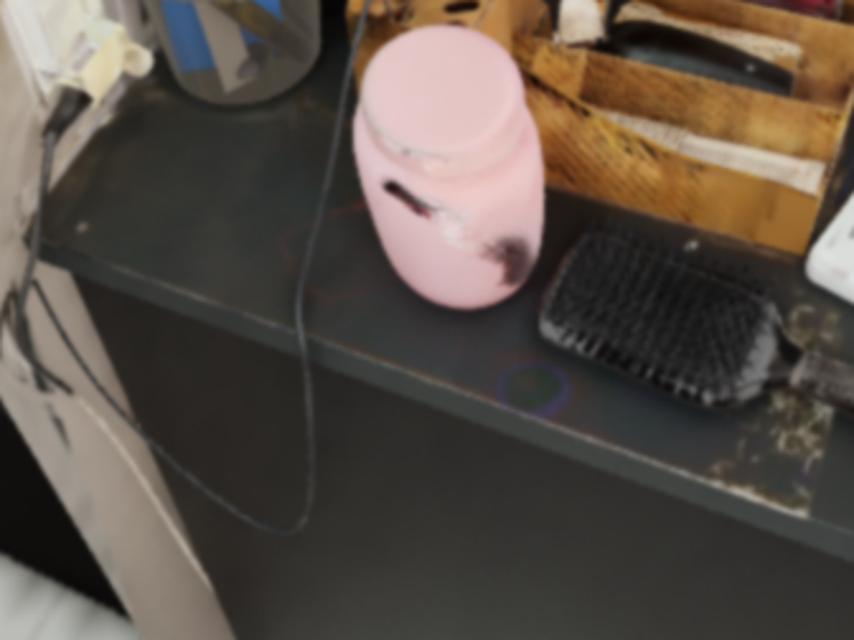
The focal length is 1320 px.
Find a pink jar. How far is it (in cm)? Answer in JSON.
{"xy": [456, 234], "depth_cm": 75.5}
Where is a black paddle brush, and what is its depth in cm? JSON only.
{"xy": [646, 308], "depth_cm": 79.7}
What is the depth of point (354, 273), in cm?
86.8
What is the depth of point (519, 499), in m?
0.93
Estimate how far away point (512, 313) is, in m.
0.83
